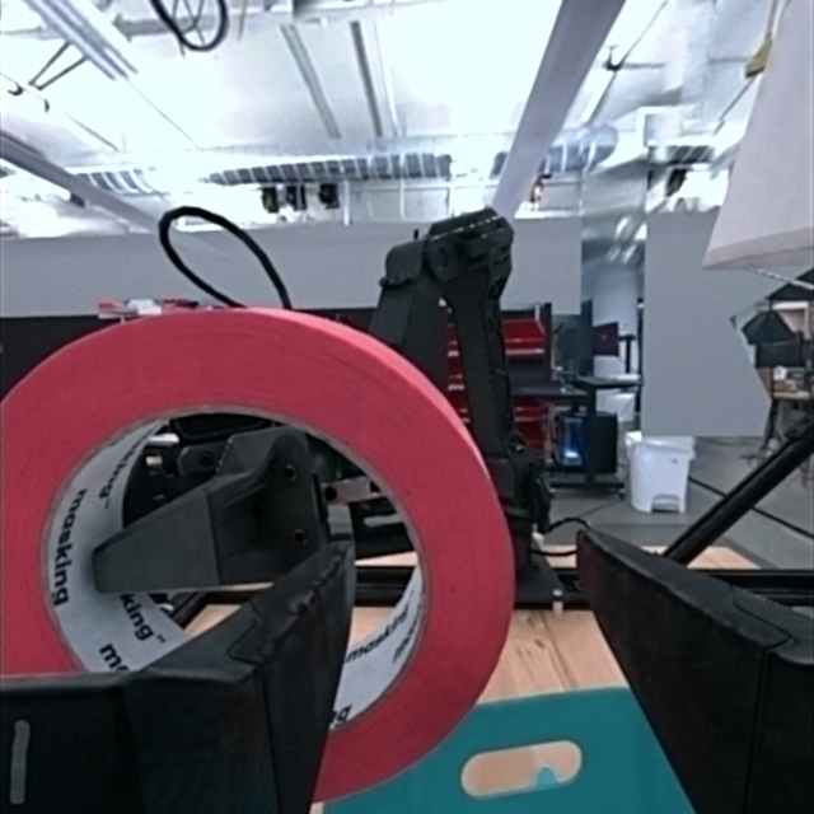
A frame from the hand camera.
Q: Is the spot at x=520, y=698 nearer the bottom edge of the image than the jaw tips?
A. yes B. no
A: A. yes
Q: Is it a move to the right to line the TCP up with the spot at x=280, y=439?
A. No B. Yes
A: A. No
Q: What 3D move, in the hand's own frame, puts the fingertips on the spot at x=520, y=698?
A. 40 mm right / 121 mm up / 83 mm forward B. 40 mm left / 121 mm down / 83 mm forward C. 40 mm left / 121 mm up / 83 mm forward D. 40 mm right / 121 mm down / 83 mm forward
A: D. 40 mm right / 121 mm down / 83 mm forward
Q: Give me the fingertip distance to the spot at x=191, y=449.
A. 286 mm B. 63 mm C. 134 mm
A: C. 134 mm
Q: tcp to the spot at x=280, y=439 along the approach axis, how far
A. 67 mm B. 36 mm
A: A. 67 mm
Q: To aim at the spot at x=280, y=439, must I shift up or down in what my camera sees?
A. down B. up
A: B. up
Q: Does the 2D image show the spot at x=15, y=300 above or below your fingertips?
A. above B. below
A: A. above
